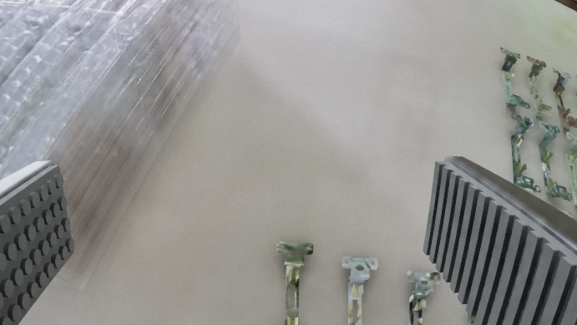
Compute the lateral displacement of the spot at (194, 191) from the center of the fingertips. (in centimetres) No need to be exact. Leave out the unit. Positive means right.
-5
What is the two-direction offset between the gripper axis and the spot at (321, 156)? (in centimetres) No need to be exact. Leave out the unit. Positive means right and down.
(7, 7)
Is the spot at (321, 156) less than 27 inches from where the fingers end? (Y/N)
Y
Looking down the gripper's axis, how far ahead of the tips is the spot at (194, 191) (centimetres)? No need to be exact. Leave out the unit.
29
